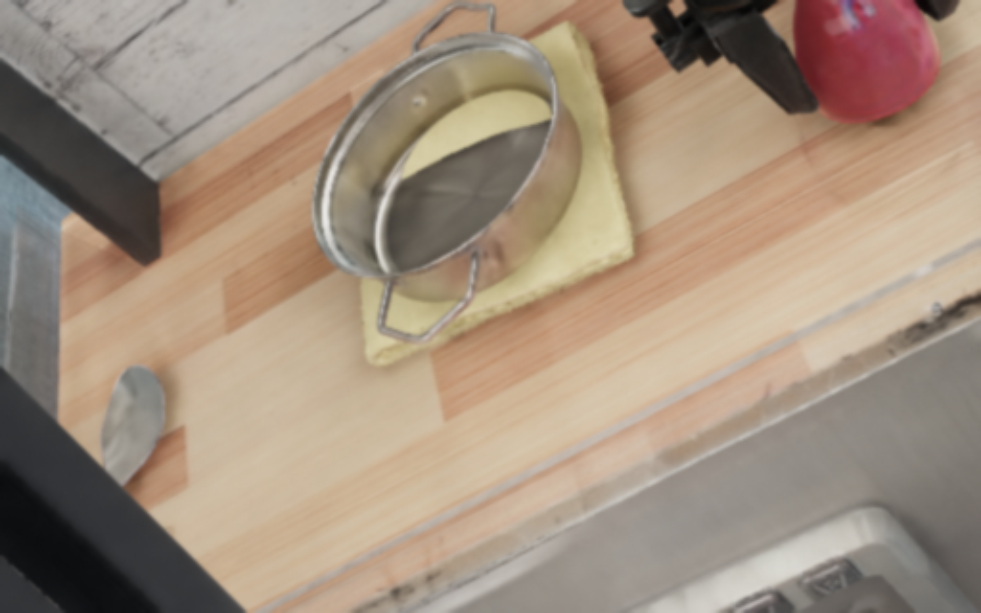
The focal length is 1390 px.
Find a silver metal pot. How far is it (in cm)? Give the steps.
Position in the image: (481, 190)
Endpoints: (346, 273), (551, 68)
Size in pixels = sqrt((551 - 346)^2 + (273 - 68)^2) = 290 px
Physical size: about 9.8 cm
Depth = focal length * physical size / size in pixels = 1390 * 9.8 / 290 = 47.0 cm
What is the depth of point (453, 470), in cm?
44.9
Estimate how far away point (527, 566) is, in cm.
48.5
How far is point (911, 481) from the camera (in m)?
0.492
